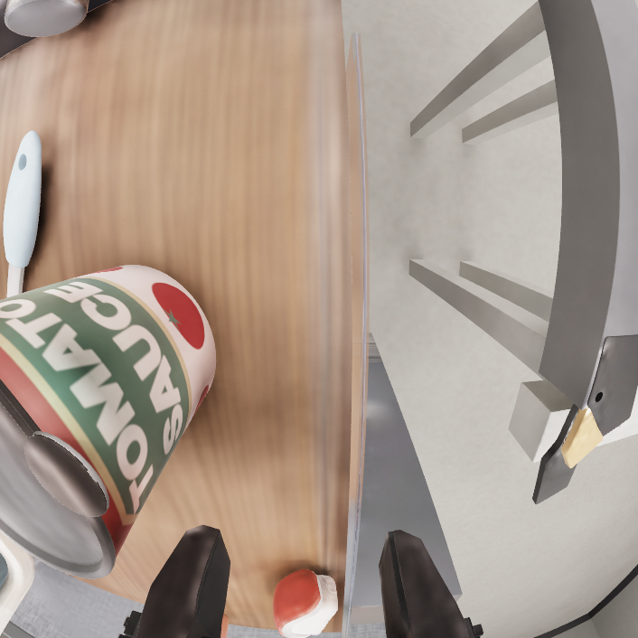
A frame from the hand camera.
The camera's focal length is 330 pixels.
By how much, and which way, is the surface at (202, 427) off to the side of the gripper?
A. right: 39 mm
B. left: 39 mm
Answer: B. left: 39 mm
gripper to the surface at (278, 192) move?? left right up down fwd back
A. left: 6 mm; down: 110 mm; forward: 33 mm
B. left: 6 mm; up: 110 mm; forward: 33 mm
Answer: B. left: 6 mm; up: 110 mm; forward: 33 mm
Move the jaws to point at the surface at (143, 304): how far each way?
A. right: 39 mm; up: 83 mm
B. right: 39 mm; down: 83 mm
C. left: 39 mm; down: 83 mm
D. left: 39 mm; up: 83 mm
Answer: D. left: 39 mm; up: 83 mm
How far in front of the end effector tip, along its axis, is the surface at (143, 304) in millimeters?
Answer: 8 mm
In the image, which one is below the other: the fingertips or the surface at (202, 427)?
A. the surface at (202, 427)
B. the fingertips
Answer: B. the fingertips
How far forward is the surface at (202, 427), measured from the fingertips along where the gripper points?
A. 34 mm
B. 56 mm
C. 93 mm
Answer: A. 34 mm
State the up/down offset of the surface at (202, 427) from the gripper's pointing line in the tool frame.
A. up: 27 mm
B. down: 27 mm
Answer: A. up: 27 mm
